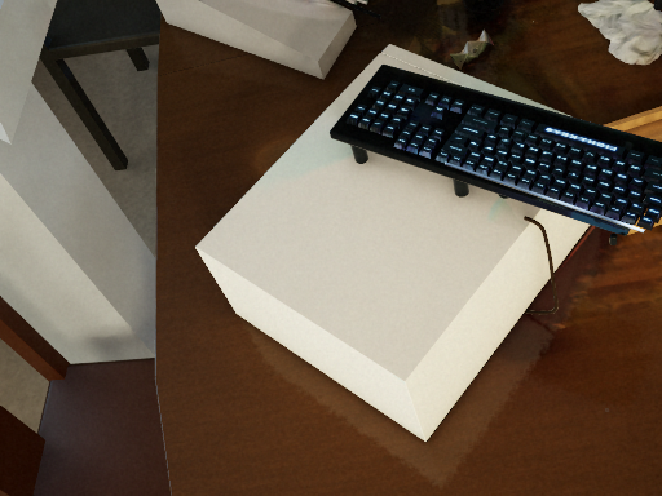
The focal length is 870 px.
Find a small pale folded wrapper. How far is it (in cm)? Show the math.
Position in the image: (471, 52)
Edge pixels: (454, 63), (489, 36)
Span in the image = √((489 - 454)² + (63 - 36)²) = 44 px
Physical span ≈ 7.4 cm
Distance from the camera = focal length × physical span / span in the image = 870 × 7.4 / 44 = 146.3 cm
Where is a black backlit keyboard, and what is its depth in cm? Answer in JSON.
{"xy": [627, 169], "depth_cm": 93.6}
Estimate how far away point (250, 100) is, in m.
1.447
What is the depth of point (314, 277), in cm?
101.1
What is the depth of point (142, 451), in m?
1.451
